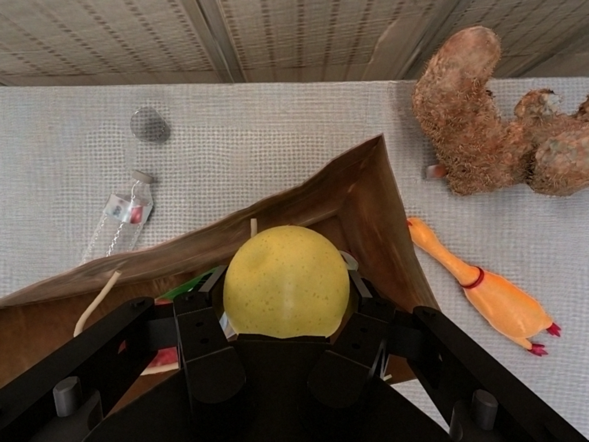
Judging by eye, the brown plush toy at column 465, row 118 is 29 centimetres from the camera.
Compared with the pear at column 271, row 296, the orange rubber chicken at column 520, row 306 is farther from the lens by 24 centimetres.
Of the spot at pixel column 381, row 414 and the clear container at column 140, row 124, the one in front from the camera's view is the spot at pixel column 381, row 414.
The spot at pixel column 305, row 380 and the clear empty bottle at column 125, row 208 differ in depth, and the closer of them is the spot at pixel column 305, row 380.
Depth comparison of the spot at pixel column 147, row 282 and the spot at pixel column 390, row 125: the farther is the spot at pixel column 390, row 125.
